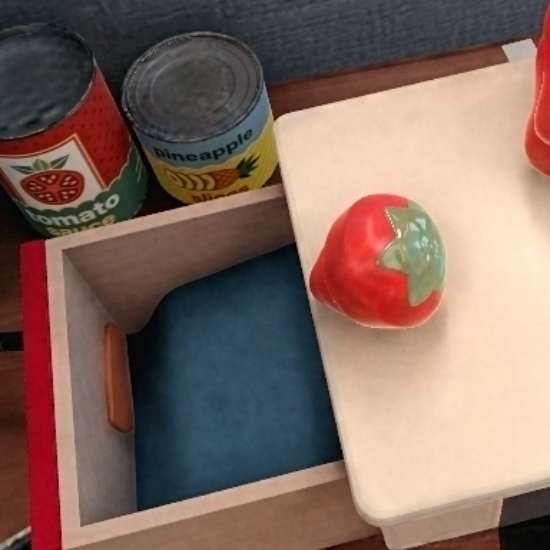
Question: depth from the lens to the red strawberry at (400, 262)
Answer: 23.2 cm.

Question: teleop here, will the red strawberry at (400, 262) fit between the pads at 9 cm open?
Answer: Yes.

